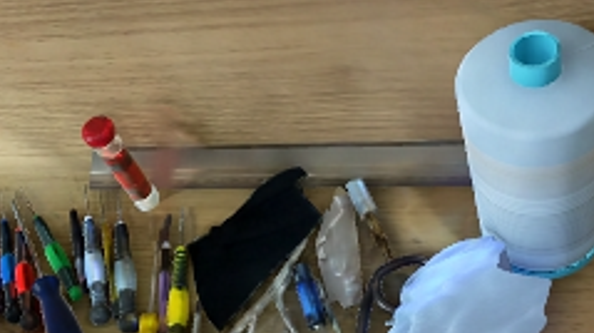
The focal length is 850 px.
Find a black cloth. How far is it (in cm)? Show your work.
Pixel: (274, 224)
Opposite edges: (196, 295), (303, 189)
Size in pixels = sqrt((303 - 196)**2 + (295 - 189)**2) = 151 px
True size ~ 10.9 cm
Depth = focal length * true size / size in pixels = 850 * 10.9 / 151 = 61.4 cm
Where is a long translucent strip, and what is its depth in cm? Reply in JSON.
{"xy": [205, 167], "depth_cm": 65.4}
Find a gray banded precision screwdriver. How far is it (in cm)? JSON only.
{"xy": [125, 254], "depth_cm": 63.3}
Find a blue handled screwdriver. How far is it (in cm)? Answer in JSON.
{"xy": [65, 329], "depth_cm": 59.6}
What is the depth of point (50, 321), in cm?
60.4
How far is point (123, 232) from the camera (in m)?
0.65
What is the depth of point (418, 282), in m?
0.51
